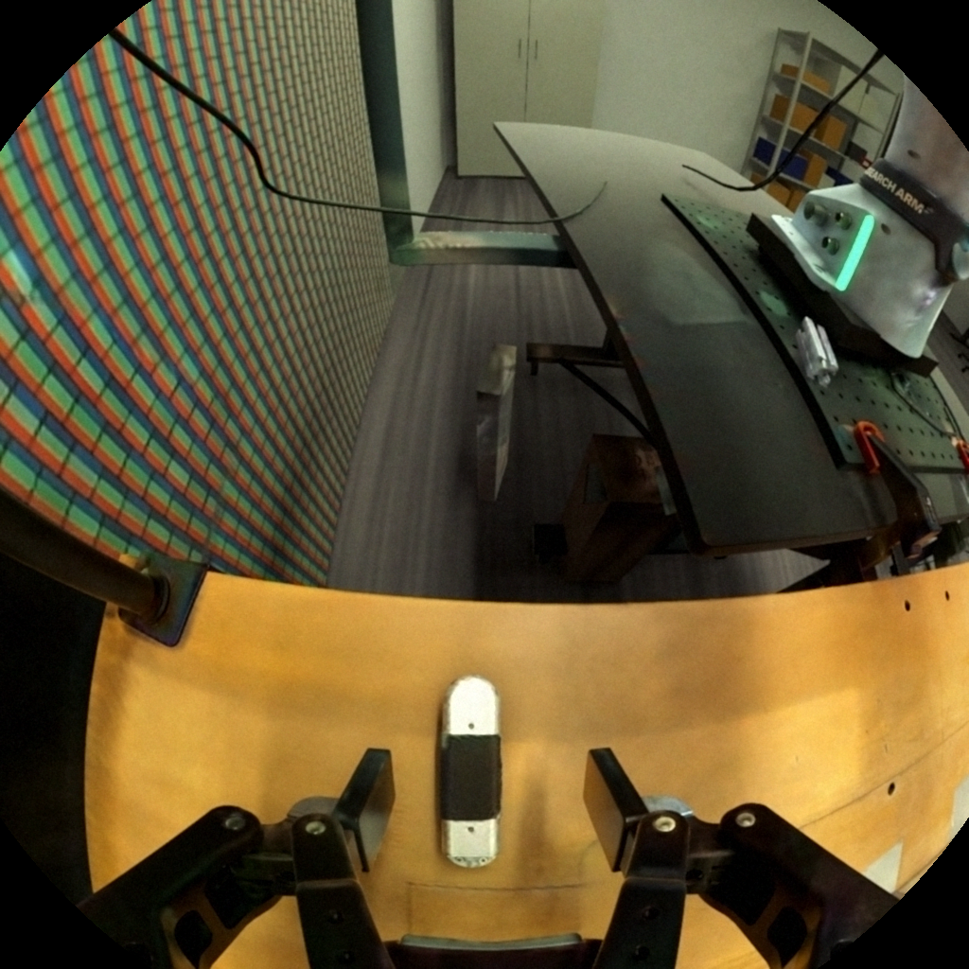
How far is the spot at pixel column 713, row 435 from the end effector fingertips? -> 0.215 m
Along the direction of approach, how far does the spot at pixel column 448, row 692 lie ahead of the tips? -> 0.036 m
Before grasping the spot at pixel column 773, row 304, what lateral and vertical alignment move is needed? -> Right: 0.269 m, up: 0.274 m
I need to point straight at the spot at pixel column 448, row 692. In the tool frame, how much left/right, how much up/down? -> Left: 0.016 m, up: 0.012 m
